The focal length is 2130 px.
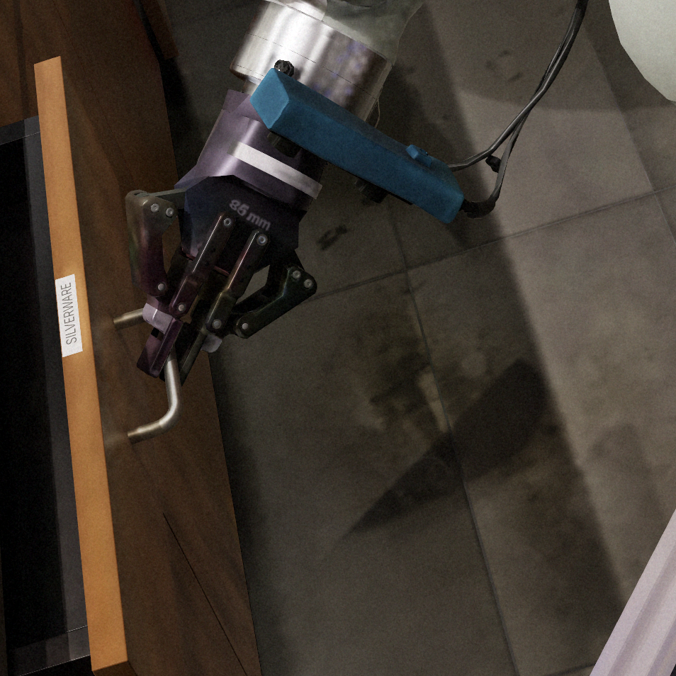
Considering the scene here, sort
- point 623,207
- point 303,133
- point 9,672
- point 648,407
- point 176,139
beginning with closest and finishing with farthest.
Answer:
1. point 9,672
2. point 303,133
3. point 648,407
4. point 623,207
5. point 176,139

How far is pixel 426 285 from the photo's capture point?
2437mm

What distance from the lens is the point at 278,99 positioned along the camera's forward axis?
3.825 ft

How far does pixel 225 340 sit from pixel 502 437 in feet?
1.259

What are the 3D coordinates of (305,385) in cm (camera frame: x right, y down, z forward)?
(-3.6, 5.3, 237.8)

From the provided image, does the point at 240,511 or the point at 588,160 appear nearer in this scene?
the point at 240,511

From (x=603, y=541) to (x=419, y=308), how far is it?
413 millimetres

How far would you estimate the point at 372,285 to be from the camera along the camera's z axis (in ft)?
8.073

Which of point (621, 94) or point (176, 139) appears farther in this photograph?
point (176, 139)

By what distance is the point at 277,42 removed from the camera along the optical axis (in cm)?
123.5

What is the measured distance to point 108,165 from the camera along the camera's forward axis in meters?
1.475

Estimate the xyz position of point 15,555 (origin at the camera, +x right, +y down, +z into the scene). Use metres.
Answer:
(-0.184, 0.124, 1.222)

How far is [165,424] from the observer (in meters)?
1.233

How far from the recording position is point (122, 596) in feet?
3.558

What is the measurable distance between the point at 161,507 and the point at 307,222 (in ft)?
4.324

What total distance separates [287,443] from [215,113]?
1.968 feet

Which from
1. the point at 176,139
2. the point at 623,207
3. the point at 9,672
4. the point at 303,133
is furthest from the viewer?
the point at 176,139

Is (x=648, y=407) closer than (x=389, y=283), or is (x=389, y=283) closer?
(x=648, y=407)

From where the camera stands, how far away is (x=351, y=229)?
253.5cm

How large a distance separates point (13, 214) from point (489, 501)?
0.884 meters

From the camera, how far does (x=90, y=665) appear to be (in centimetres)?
109.7

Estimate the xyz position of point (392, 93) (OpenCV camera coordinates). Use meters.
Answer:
(0.069, -0.307, 2.688)

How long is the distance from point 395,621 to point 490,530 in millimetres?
138
